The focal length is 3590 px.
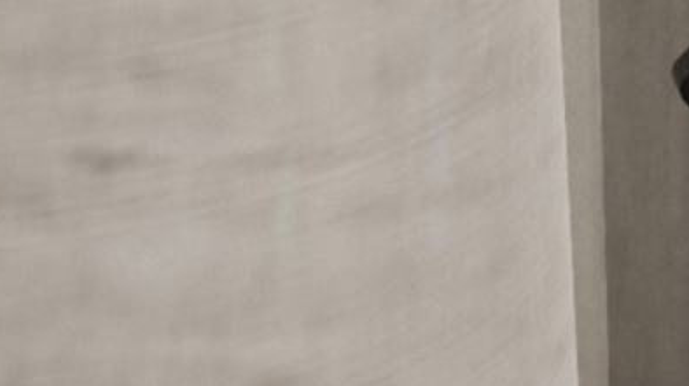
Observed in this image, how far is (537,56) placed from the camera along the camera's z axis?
0.231 m

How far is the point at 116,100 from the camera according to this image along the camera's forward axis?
0.667 ft

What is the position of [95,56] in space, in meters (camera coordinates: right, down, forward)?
(-0.014, -0.008, 0.202)

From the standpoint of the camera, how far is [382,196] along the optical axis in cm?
21.6

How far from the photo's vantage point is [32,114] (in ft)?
0.662

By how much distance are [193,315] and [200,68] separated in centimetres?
1.5

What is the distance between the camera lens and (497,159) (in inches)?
8.89

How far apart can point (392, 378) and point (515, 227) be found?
0.049ft

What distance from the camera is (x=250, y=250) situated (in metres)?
0.211

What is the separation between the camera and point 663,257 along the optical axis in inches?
79.10

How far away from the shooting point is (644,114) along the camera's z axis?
6.459 ft

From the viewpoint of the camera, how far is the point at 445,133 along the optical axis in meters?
0.220

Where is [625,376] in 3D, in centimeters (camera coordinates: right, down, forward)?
(15.8, 10.3, 202.2)

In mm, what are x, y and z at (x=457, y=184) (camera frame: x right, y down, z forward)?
(7, -1, 222)
